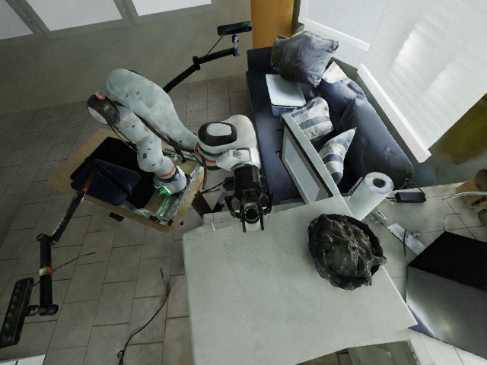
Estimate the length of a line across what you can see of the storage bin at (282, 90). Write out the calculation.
Actual size ≈ 30.8 cm
Edge pixels: (268, 90), (301, 90)
Apparent size = 301 - 268 = 33 px
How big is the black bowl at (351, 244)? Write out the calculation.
Actual size ≈ 17.4 cm
Edge pixels: (313, 262), (377, 237)
Apparent size = √((377 - 313)² + (262 - 237)²) = 69 px
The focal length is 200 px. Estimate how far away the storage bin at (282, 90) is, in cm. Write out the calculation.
Depth = focal length × actual size / apparent size = 200 × 30.8 / 33 = 186.7 cm
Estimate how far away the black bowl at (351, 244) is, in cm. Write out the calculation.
Depth = focal length × actual size / apparent size = 200 × 17.4 / 69 = 50.4 cm
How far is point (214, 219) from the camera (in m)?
0.97
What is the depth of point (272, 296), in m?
0.52
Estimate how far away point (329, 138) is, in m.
1.81
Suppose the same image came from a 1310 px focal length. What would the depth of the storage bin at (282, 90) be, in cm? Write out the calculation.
Depth = focal length × actual size / apparent size = 1310 × 30.8 / 33 = 1222.7 cm
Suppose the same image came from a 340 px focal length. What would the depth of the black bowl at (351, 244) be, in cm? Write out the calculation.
Depth = focal length × actual size / apparent size = 340 × 17.4 / 69 = 85.7 cm
